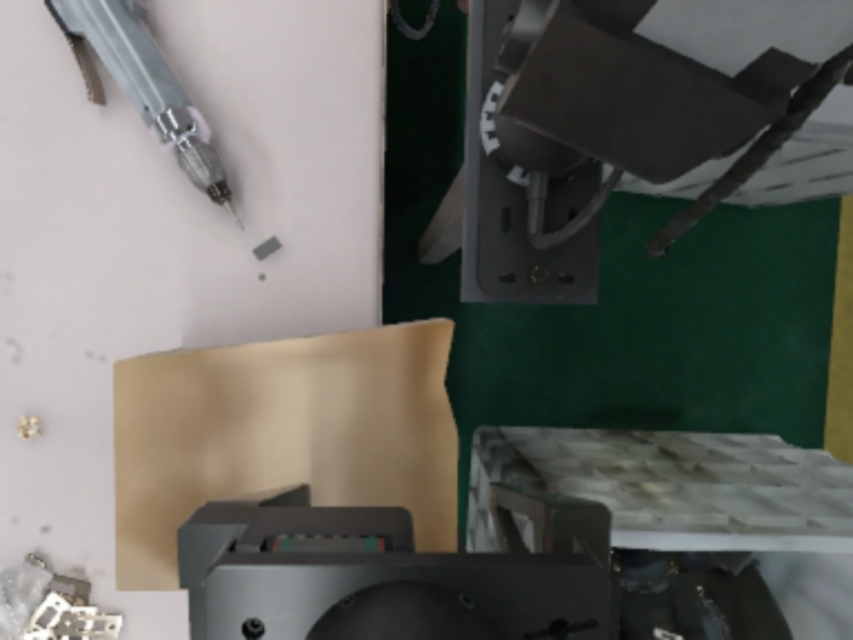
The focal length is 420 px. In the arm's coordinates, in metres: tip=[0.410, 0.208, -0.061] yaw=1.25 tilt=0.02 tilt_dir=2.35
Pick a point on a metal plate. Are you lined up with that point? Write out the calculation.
Metal plate: pixel (65, 616)
Where the gripper would land: (399, 481)
Gap right in the image ~ -0.219 m
Gap up in the image ~ -0.116 m
Image right, in the arm's axes = (cos(yaw), sin(yaw)) = (cos(1.25), sin(1.25)) = (0.315, 0.949)
Image up, in the arm's axes = (-sin(yaw), cos(yaw)) = (-0.949, 0.315)
Move = gap right * image right + gap up * image up = -0.219 * (0.315, 0.949) + (-0.116) * (-0.949, 0.315) = (0.041, -0.244) m
New position = tip + move = (0.410, 0.208) + (0.041, -0.244) = (0.451, -0.036) m
Distance to move = sqrt(0.041**2 + (-0.244)**2) = 0.247 m
Lined up (within 0.02 m)? 0.247 >= 0.02, so no
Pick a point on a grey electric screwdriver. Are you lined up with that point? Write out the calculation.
Grey electric screwdriver: pixel (165, 123)
Where the gripper would land: (399, 481)
Gap right in the image ~ -0.134 m
Gap up in the image ~ 0.195 m
Image right, in the arm's axes = (cos(yaw), sin(yaw)) = (cos(1.25), sin(1.25)) = (0.315, 0.949)
Image up, in the arm's axes = (-sin(yaw), cos(yaw)) = (-0.949, 0.315)
Move = gap right * image right + gap up * image up = -0.134 * (0.315, 0.949) + 0.195 * (-0.949, 0.315) = (-0.227, -0.066) m
New position = tip + move = (0.410, 0.208) + (-0.227, -0.066) = (0.183, 0.142) m
Distance to move = sqrt((-0.227)**2 + (-0.066)**2) = 0.236 m
Lined up (within 0.02 m)? 0.236 >= 0.02, so no
